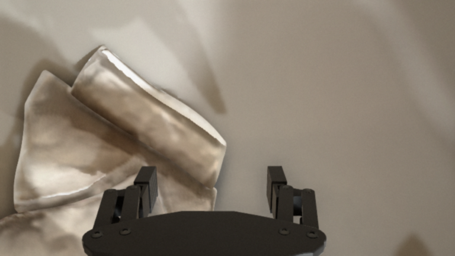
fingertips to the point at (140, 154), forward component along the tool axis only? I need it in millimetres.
approx. 27 millimetres
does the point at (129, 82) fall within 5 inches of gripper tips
yes
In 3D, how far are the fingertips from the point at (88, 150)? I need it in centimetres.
approx. 8.0 centimetres
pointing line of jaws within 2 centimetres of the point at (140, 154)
no
